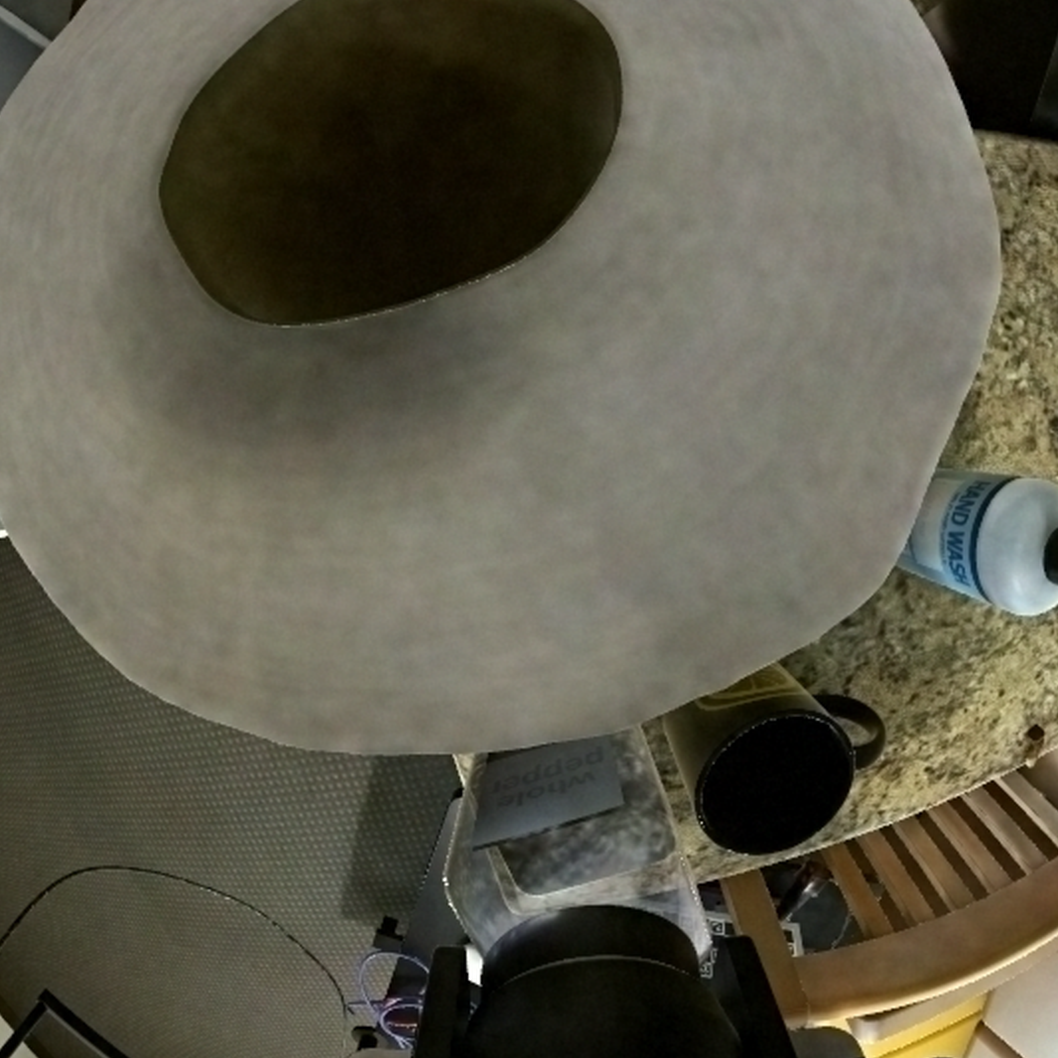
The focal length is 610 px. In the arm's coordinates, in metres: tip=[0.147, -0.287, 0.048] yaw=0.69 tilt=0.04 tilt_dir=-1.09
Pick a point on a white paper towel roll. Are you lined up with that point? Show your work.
White paper towel roll: pixel (433, 143)
Where the gripper would land: (580, 806)
Error right in the image ≈ -0.030 m
Error up in the image ≈ 0.163 m
Image right, in the arm's axes = (cos(yaw), sin(yaw)) = (cos(0.69), sin(0.69)) = (0.771, 0.637)
Image up, in the arm's axes = (-sin(yaw), cos(yaw)) = (-0.637, 0.771)
Move = error right × image right + error up × image up = -0.030 × (0.771, 0.637) + 0.163 × (-0.637, 0.771) = (-0.127, 0.107) m
Target = tip + move = (0.147, -0.287) + (-0.127, 0.107) = (0.020, -0.180) m
Distance to move = √((-0.127)² + 0.107²) = 0.166 m
Lined up (within 0.02 m)? 0.166 ≥ 0.02, so no
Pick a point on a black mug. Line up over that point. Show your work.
Black mug: pixel (794, 783)
Where the gripper would land: (580, 806)
Error right in the image ≈ 0.128 m
Error up in the image ≈ -0.076 m (measured parallel to the ground, though from here the point appears above the landing spot)
Image right, in the arm's axes = (cos(yaw), sin(yaw)) = (cos(0.69), sin(0.69)) = (0.771, 0.637)
Image up, in the arm's axes = (-sin(yaw), cos(yaw)) = (-0.637, 0.771)
Move = error right × image right + error up × image up = 0.128 × (0.771, 0.637) + (-0.076) × (-0.637, 0.771) = (0.147, 0.023) m
Target = tip + move = (0.147, -0.287) + (0.147, 0.023) = (0.294, -0.264) m
Distance to move = √(0.147² + 0.023²) = 0.149 m
Already lined up (within 0.02 m)? 0.149 ≥ 0.02, so no
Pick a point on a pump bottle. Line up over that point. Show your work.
Pump bottle: pixel (1021, 525)
Where the gripper would land: (580, 806)
Error right in the image ≈ 0.200 m
Error up in the image ≈ 0.079 m
Image right, in the arm's axes = (cos(yaw), sin(yaw)) = (cos(0.69), sin(0.69)) = (0.771, 0.637)
Image up, in the arm's axes = (-sin(yaw), cos(yaw)) = (-0.637, 0.771)
Move = error right × image right + error up × image up = 0.200 × (0.771, 0.637) + 0.079 × (-0.637, 0.771) = (0.104, 0.188) m
Target = tip + move = (0.147, -0.287) + (0.104, 0.188) = (0.251, -0.099) m
Distance to move = √(0.104² + 0.188²) = 0.215 m
Already lined up (within 0.02 m)? 0.215 ≥ 0.02, so no
